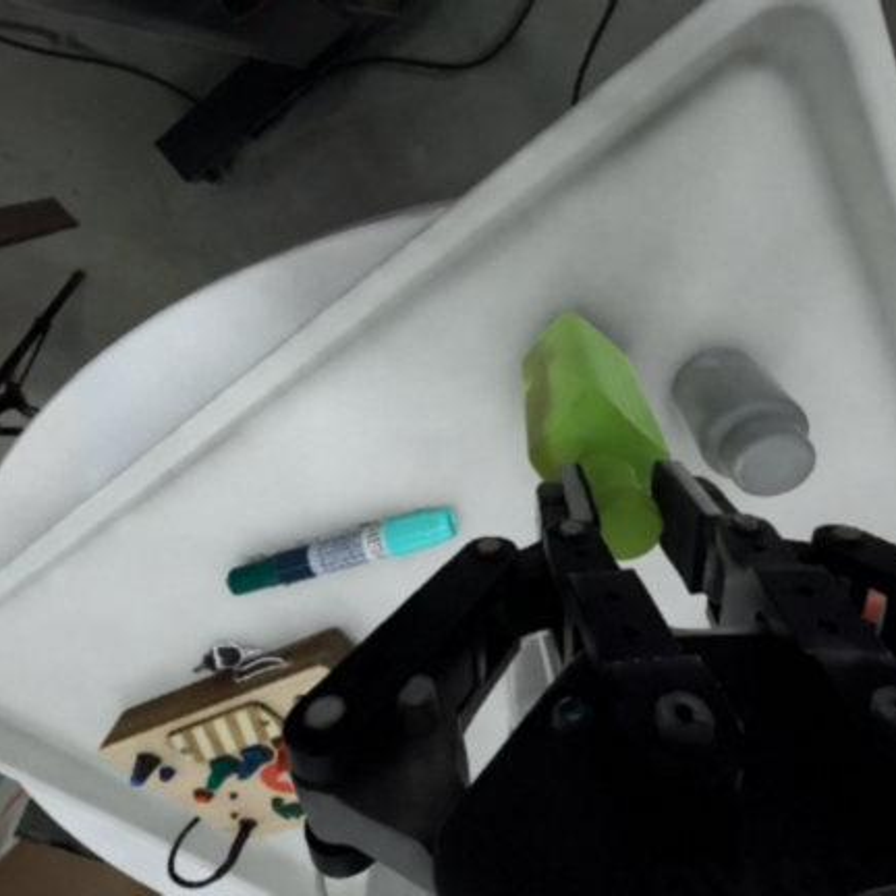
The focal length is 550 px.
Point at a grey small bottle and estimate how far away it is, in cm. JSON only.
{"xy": [758, 455], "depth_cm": 20.8}
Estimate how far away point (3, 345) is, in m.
1.03
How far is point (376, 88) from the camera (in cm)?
82.4
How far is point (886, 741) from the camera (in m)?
0.06
